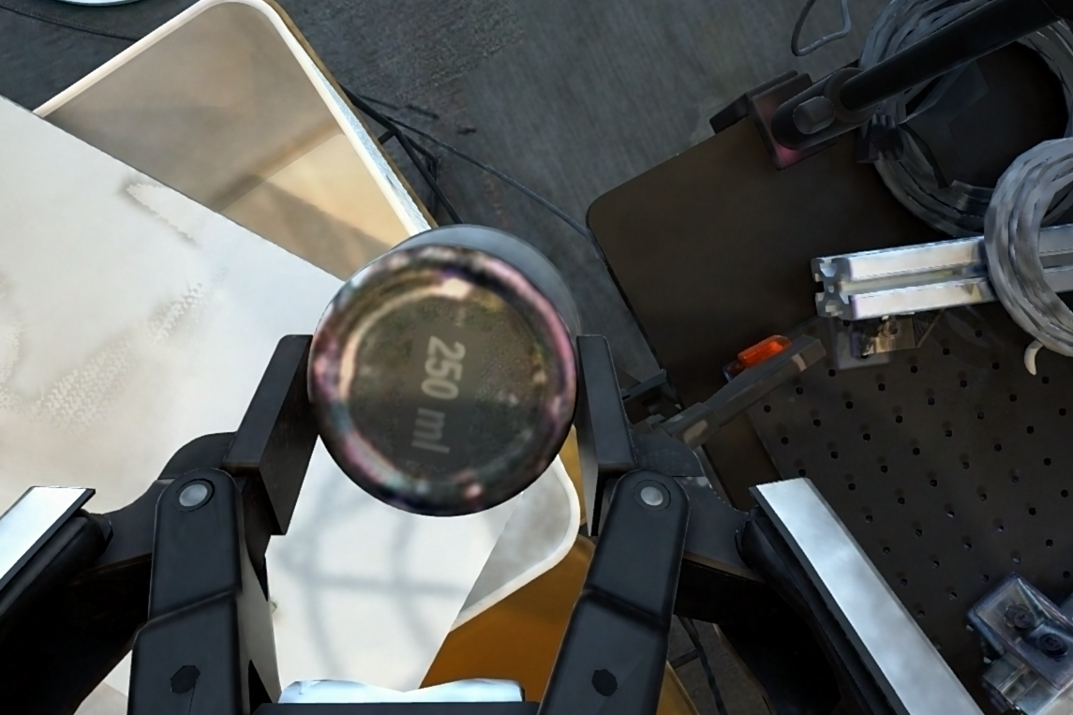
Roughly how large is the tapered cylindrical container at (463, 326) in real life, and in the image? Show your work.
Actual size ≈ 5.4 cm
Opposite edges: (309, 356), (579, 383)
Size in pixels = √((579 - 309)² + (383 - 356)²) = 271 px
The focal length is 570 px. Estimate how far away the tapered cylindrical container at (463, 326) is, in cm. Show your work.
Distance from the camera = focal length · actual size / size in pixels = 570 · 5.4 / 271 = 11.4 cm
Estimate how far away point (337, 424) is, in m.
0.113
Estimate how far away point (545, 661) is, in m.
0.407
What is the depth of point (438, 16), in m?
1.125
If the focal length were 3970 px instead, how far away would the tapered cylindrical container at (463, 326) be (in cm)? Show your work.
Distance from the camera = focal length · actual size / size in pixels = 3970 · 5.4 / 271 = 79.1 cm
